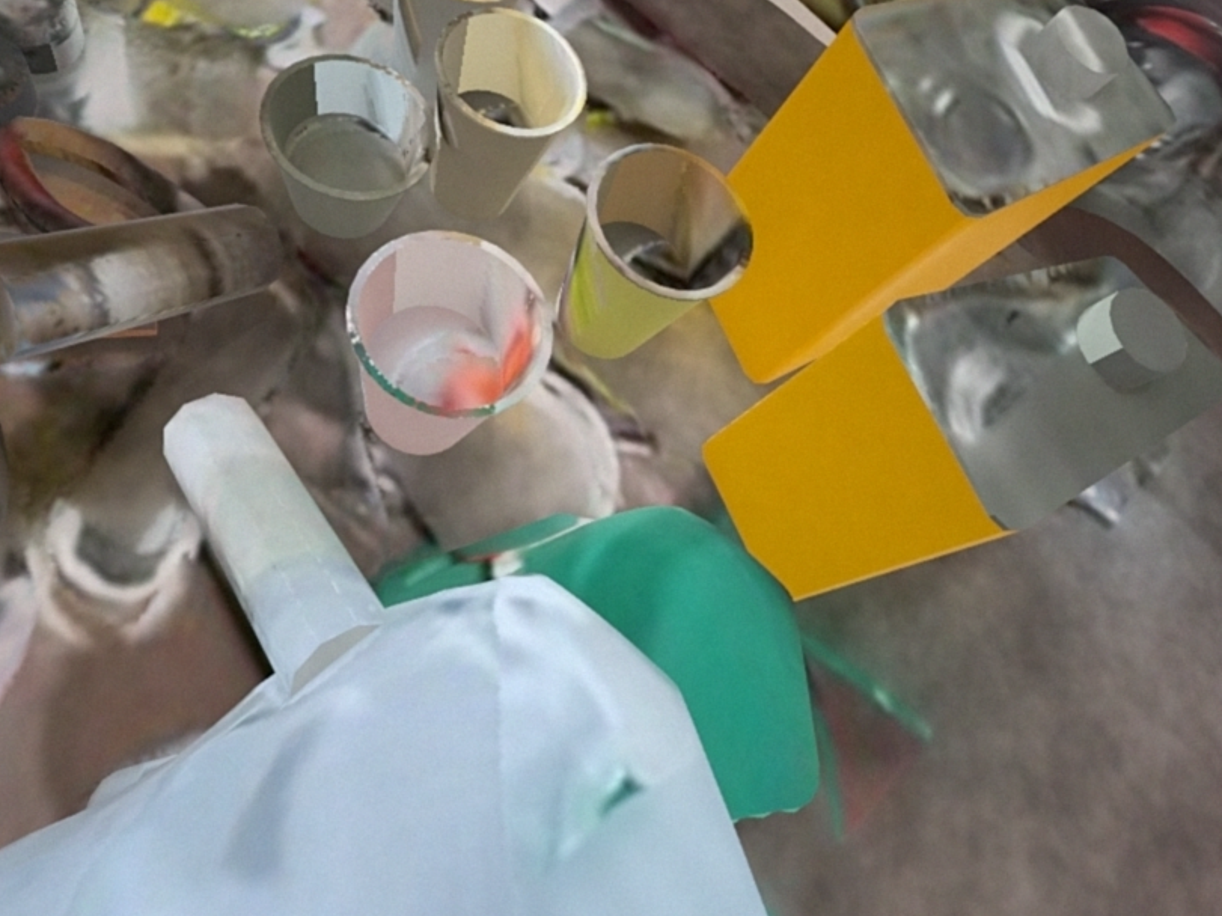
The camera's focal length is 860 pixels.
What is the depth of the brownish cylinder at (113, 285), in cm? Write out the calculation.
Real span ≈ 4.4 cm
Edges: (104, 224), (120, 331)
Apparent span = √((120 - 104)² + (331 - 224)²) = 108 px
Distance = focal length · real span / apparent span = 860 · 4.4 / 108 = 35.0 cm
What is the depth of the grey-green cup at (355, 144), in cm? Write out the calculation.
Real span ≈ 8.7 cm
Edges: (314, 56), (388, 215)
Apparent span = √((388 - 314)² + (215 - 56)²) = 175 px
Distance = focal length · real span / apparent span = 860 · 8.7 / 175 = 42.8 cm
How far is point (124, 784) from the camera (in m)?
0.369
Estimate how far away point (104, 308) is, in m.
0.345
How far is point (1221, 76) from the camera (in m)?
0.557
